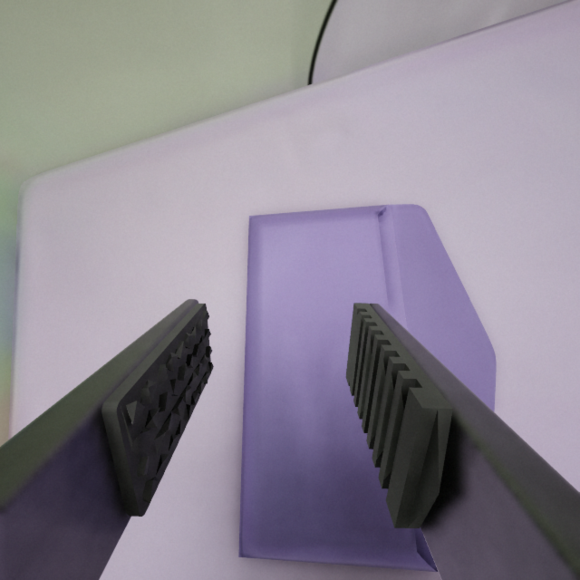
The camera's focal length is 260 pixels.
**What's the approach-axis offset to the point at [291, 295] from the fingertips? Round it.**
10 cm.

**Gripper needs to go left or right to reach the point at [359, 503]?**
Right.

**Depth to the point at [359, 503], please. Round it.**
14 cm.

**In tool terms, how much left/right and up/down until the tool tip points at the point at [425, 242]? Round it.**
10 cm to the right / 1 cm up.

**Up-down offset from the TCP line to the point at [359, 503], per the wrist camera? Round it.**
12 cm down.

**How far does the TCP still need to travel forward to reach the level of the point at [425, 242]? Round it.**
12 cm.

